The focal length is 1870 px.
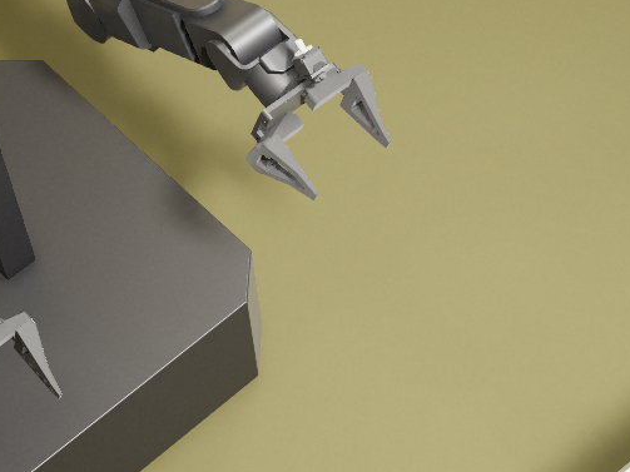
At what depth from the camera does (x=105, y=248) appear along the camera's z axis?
2.65 m

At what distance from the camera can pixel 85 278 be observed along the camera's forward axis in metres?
2.63

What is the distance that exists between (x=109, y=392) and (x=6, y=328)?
2.374 ft

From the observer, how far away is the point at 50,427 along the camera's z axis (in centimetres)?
249.9

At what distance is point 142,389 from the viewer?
2.54 m

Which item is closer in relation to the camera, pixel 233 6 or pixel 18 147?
pixel 233 6

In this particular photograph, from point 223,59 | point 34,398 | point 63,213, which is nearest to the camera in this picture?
point 223,59

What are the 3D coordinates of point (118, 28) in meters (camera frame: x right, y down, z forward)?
(-0.226, -0.239, 2.146)

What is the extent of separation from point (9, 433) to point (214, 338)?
0.31 meters

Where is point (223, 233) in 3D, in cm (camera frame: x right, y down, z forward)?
(-13.0, -0.4, 265.8)

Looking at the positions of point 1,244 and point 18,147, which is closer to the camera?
point 1,244

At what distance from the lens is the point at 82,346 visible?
256.7cm

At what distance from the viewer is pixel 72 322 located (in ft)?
8.49

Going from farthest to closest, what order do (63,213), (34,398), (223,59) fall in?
(63,213) → (34,398) → (223,59)

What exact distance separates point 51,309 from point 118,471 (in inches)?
9.81

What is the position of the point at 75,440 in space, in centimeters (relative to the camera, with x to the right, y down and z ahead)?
(-31.9, 27.2, 249.2)

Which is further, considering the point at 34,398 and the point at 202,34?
the point at 34,398

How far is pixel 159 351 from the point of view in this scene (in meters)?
2.56

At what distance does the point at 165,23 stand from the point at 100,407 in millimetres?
666

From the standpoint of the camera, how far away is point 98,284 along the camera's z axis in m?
2.62

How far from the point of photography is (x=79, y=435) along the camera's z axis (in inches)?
98.11

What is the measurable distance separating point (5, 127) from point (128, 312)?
38.6cm

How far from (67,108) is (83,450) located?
1.821 ft
